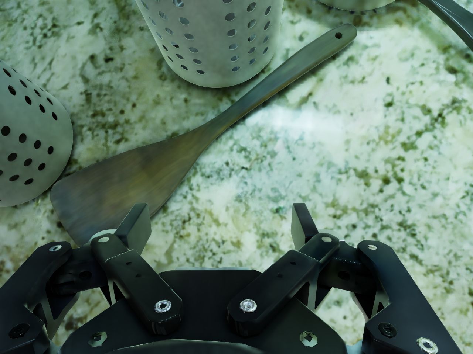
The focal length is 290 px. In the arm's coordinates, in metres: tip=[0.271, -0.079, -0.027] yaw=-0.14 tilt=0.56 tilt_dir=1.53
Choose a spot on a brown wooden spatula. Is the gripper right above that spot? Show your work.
Brown wooden spatula: pixel (128, 172)
Where the gripper would land: (230, 215)
Gap right in the image ≈ -0.089 m
Gap up in the image ≈ 0.039 m
Image right, in the arm's axes = (cos(yaw), sin(yaw)) = (cos(-0.14), sin(-0.14)) = (0.990, -0.140)
Image up, in the arm's axes = (-sin(yaw), cos(yaw)) = (0.140, 0.990)
Move = gap right × image right + gap up × image up = -0.089 × (0.990, -0.140) + 0.039 × (0.140, 0.990) = (-0.083, 0.051) m
Goal = tip + move = (0.271, -0.079) + (-0.083, 0.051) = (0.188, -0.028) m
Length of the move = √((-0.083)² + 0.051²) = 0.097 m
Lined up (within 0.02 m)? 0.097 ≥ 0.02, so no
